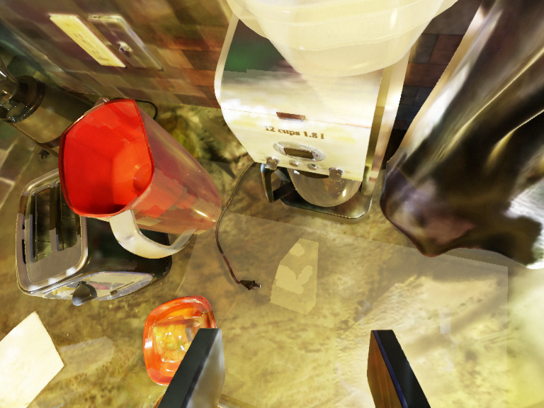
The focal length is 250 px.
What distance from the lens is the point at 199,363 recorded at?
7.1 centimetres

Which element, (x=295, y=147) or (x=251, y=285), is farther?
(x=251, y=285)

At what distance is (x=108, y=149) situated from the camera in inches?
19.89

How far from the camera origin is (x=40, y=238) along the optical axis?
1.667ft

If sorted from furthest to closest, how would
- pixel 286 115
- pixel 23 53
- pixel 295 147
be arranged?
pixel 23 53
pixel 295 147
pixel 286 115

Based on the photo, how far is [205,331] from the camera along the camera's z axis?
8.2 cm

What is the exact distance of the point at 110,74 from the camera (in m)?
0.72

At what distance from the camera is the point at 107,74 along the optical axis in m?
0.72

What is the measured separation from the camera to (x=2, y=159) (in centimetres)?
79.3

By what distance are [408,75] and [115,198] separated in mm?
557

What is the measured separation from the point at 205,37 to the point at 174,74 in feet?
0.58

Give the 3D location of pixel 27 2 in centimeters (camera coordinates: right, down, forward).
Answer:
(-46.6, -39.1, 55.2)

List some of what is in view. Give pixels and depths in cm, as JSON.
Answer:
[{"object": "red pitcher", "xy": [173, 195], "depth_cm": 42.9}, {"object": "paper napkin", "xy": [24, 369], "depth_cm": 62.7}]

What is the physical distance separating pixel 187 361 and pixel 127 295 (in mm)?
624

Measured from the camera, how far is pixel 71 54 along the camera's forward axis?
68.3 centimetres

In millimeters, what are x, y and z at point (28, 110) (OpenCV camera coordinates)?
(-553, -216, 657)

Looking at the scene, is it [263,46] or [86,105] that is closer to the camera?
[263,46]

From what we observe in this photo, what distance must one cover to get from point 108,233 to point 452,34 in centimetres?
62.5
